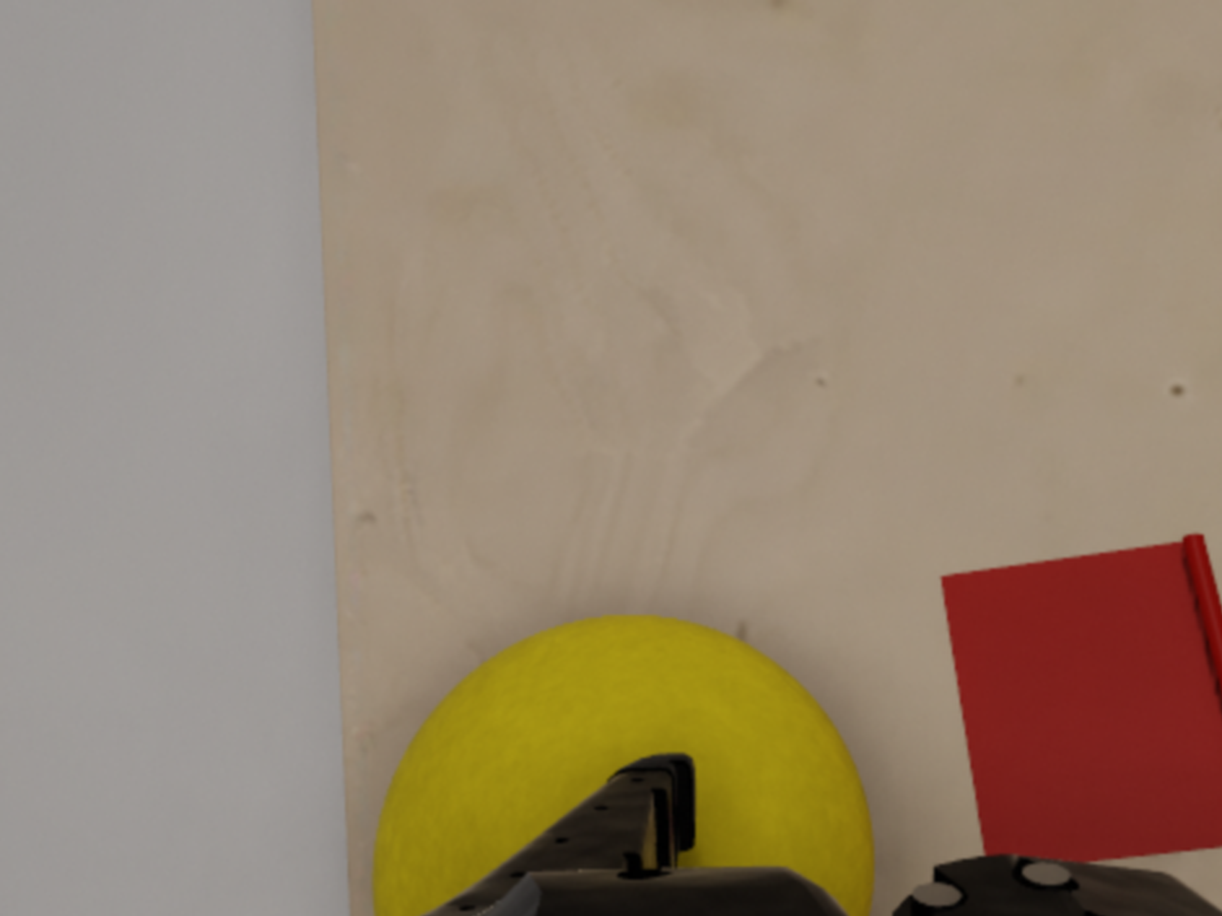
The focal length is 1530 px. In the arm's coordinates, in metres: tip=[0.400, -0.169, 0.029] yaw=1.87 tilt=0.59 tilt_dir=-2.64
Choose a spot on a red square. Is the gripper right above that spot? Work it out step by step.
Red square: at (1065, 688)
Going straight down, the gripper lands at: (809, 798)
Error right in the picture ~ 0.039 m
Error up in the picture ~ 0.020 m
Picture right, in the arm's axes = (cos(yaw), sin(yaw)) = (cos(1.87), sin(1.87)) = (-0.295, 0.956)
Picture up, in the arm's axes = (-sin(yaw), cos(yaw)) = (-0.956, -0.295)
Move = error right * picture right + error up * picture up = 0.039 * (-0.295, 0.956) + 0.020 * (-0.956, -0.295) = (-0.031, 0.031) m
New position = tip + move = (0.400, -0.169) + (-0.031, 0.031) = (0.369, -0.138) m
Length of the move = sqrt((-0.031)**2 + 0.031**2) = 0.044 m
Lined up (within 0.02 m)? 0.044 >= 0.02, so no
